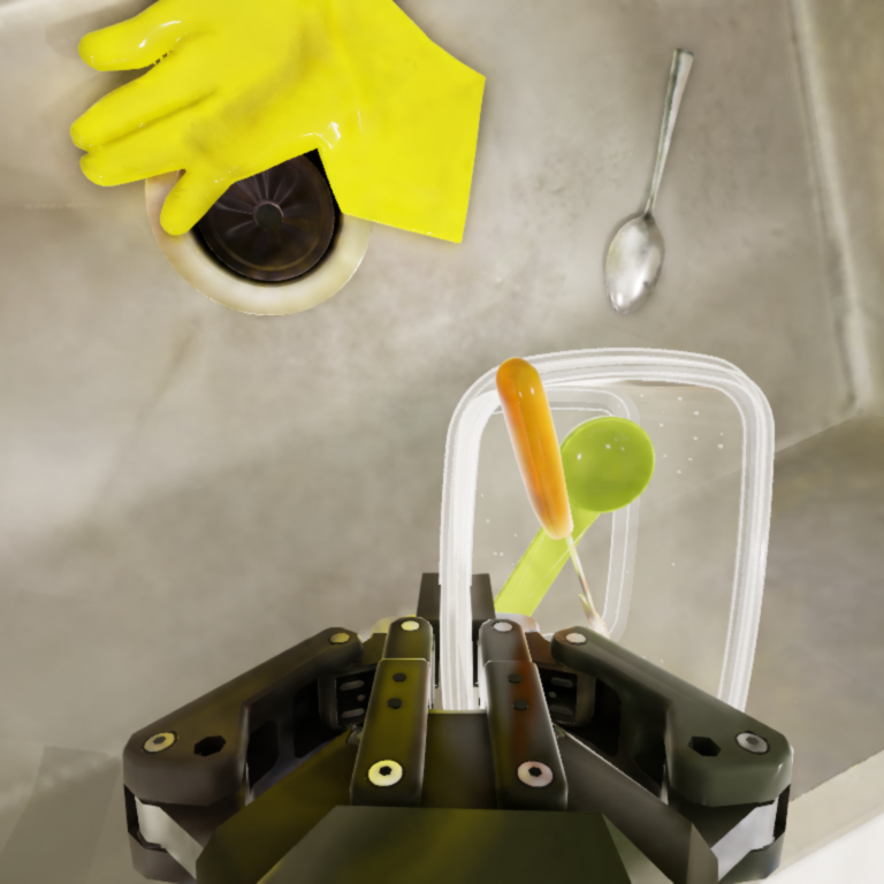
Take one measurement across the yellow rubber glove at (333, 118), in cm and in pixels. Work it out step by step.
Real size ~ 20.0 cm
Endpoints: (85, 111), (478, 123)
Apparent size = sqrt((478 - 85)**2 + (123 - 111)**2) = 393 px
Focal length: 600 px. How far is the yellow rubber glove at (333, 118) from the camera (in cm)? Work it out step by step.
Distance = focal length * real size / apparent size = 600 * 20.0 / 393 = 30.5 cm
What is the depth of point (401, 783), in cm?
10.0
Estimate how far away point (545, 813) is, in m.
0.073
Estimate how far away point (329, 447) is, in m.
0.372
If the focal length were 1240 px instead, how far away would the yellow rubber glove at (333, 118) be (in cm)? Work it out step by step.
Distance = focal length * real size / apparent size = 1240 * 20.0 / 393 = 63.1 cm
